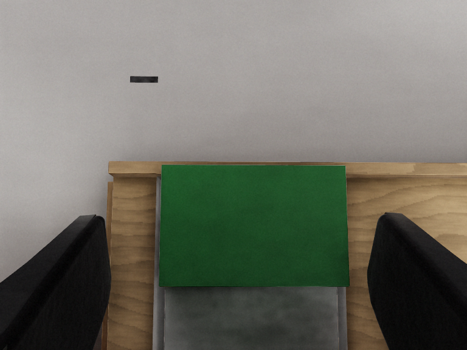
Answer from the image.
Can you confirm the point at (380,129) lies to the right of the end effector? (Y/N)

Y

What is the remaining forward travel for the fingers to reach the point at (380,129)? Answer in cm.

7.8 cm

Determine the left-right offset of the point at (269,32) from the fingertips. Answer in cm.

right by 1.4 cm

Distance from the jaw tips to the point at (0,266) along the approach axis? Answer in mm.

46 mm

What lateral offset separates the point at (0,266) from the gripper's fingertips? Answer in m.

left by 0.087 m

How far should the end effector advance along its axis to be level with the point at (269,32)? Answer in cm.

10.2 cm

